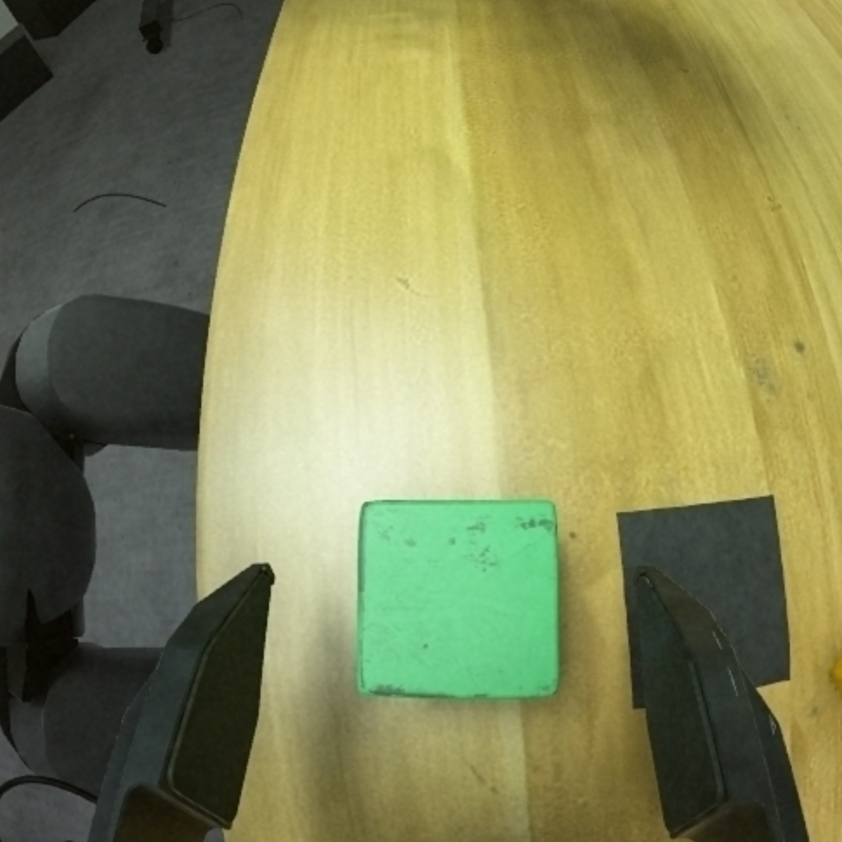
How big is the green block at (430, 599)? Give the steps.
Actual size: about 3.9 cm
Edges: (358, 599), (559, 599)
Size in the image = 559 - 358 = 201 px
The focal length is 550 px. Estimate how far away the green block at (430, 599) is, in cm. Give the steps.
Distance = focal length * actual size / size in the image = 550 * 3.9 / 201 = 10.7 cm
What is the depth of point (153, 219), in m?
1.136
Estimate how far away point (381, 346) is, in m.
0.162
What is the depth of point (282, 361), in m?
0.162
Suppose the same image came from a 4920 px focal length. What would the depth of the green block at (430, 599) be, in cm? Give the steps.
Distance = focal length * actual size / size in the image = 4920 * 3.9 / 201 = 95.5 cm
